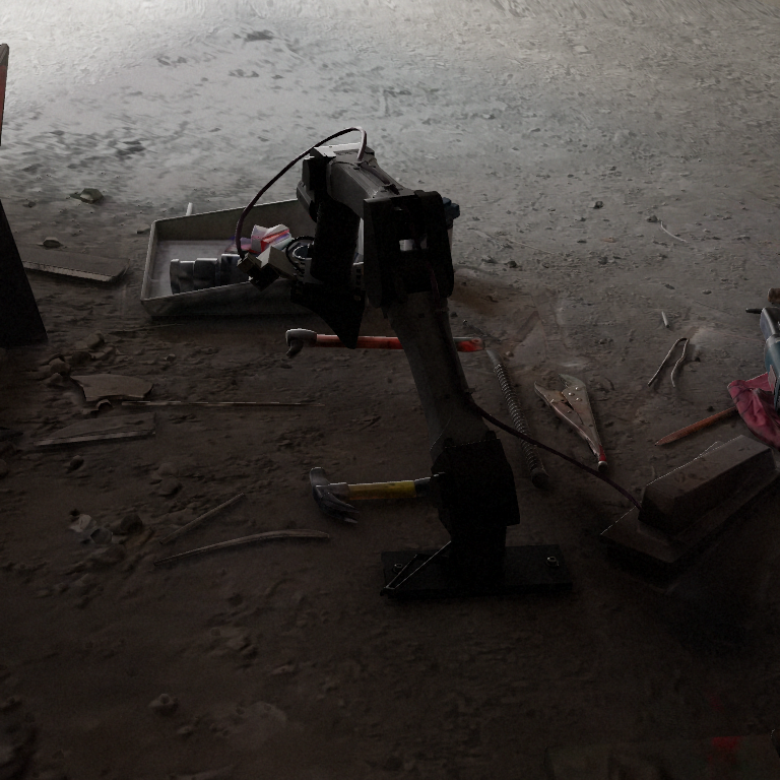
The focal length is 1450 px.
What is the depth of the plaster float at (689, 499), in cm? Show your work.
Physical span: about 9.0 cm
Opposite edges: (667, 473), (716, 533)
Span in pixels = sqrt((716 - 667)^2 + (533 - 473)^2) = 77 px
Distance = focal length * physical span / span in pixels = 1450 * 9.0 / 77 = 169.5 cm
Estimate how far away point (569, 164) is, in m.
2.810
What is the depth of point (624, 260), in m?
2.437
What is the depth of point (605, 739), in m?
1.432
